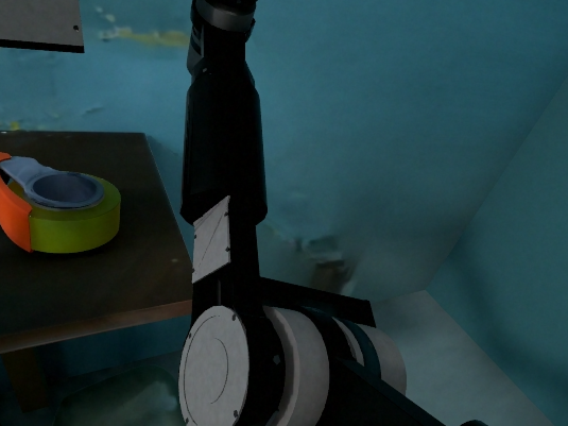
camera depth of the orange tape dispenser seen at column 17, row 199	40.5 centimeters.
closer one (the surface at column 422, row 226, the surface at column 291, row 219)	The surface at column 291, row 219.
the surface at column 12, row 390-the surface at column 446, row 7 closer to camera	The surface at column 446, row 7.
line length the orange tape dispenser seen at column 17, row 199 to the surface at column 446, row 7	88.0 centimeters.
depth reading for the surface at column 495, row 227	141.1 centimeters.
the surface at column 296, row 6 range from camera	70.0 centimeters.
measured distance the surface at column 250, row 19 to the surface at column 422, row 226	114.9 centimeters.
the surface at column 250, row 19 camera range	37.2 centimeters.
